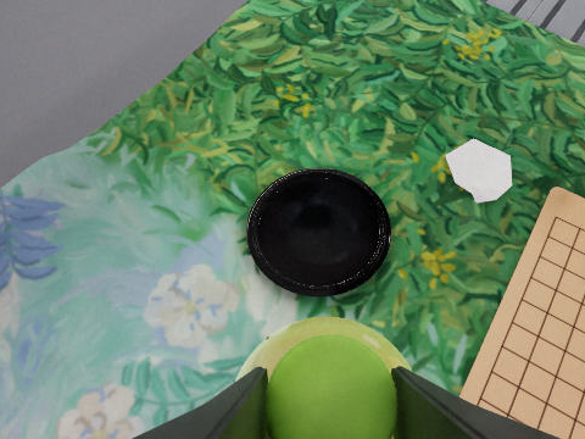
Please give distance of point (507, 174) from the black bowl lid at (305, 217).
20.6 centimeters
Please give distance of point (351, 0) from point (358, 438).
59.0 centimeters
Please give distance of point (335, 367) from point (135, 15).
187.5 centimeters
Please give distance of point (46, 353) from point (112, 220).
12.6 centimeters
Which is the closer of the two, point (507, 174) or point (358, 438)?
point (358, 438)
depth from camera for point (351, 0)
59.0 centimeters
So how far away from us is the black bowl lid at (305, 217) in this picture?
43.8 centimeters
